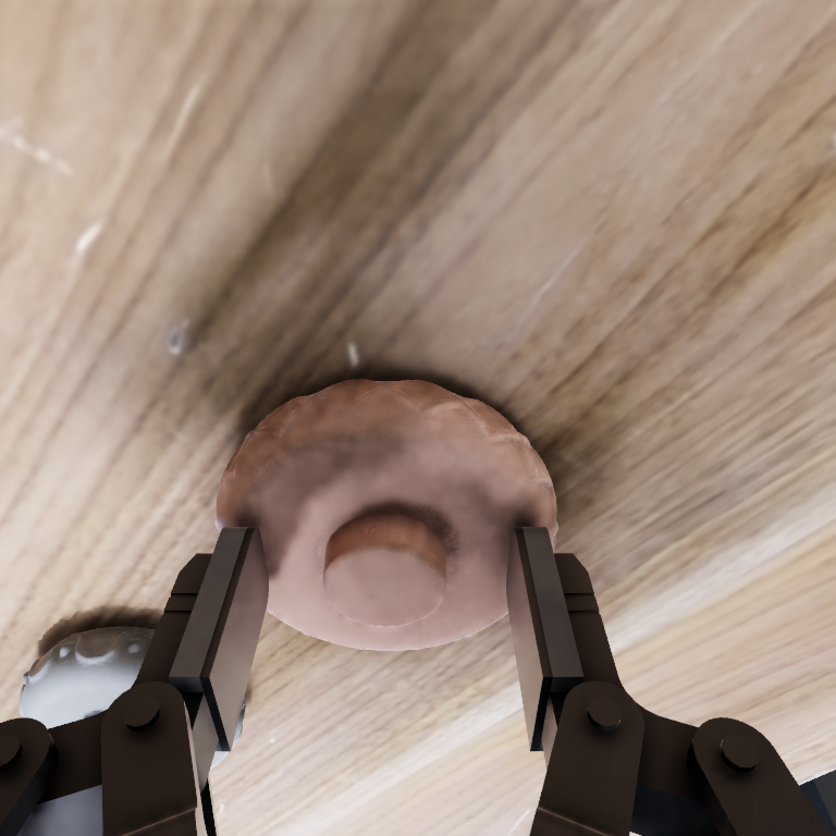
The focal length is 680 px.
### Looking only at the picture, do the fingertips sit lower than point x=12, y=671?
no

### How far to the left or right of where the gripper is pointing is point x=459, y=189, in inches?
0.6 in right

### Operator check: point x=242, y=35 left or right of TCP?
left

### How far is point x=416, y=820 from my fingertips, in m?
about 0.161 m

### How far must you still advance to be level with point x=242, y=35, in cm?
about 2.1 cm

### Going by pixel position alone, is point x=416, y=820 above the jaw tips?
no

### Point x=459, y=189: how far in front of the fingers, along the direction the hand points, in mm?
about 21 mm

